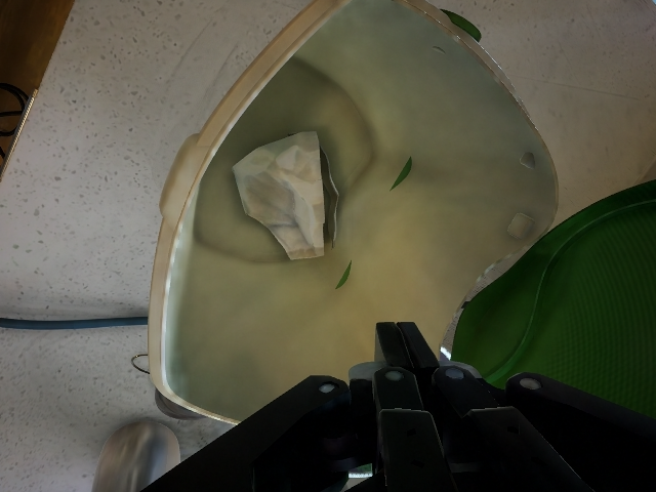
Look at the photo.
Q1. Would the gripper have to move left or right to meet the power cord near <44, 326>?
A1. Left.

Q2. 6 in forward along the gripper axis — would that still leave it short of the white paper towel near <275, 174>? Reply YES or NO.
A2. YES.

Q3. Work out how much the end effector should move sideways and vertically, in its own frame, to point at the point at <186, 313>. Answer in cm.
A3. Left by 12.4 cm, down by 5.2 cm.

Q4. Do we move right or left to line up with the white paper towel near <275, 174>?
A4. Left.

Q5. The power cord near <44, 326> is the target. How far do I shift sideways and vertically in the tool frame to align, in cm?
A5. Left by 27.4 cm, down by 9.3 cm.

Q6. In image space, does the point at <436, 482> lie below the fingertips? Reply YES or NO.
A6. YES.

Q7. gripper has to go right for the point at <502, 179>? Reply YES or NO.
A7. YES.

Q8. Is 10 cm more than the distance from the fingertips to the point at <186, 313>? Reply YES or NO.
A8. NO.

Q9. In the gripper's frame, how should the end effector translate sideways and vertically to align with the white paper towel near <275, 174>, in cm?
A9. Left by 6.1 cm, up by 4.4 cm.

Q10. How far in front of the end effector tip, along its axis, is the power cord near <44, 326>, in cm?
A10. 24.0 cm.

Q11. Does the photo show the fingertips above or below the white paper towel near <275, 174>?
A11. Below.

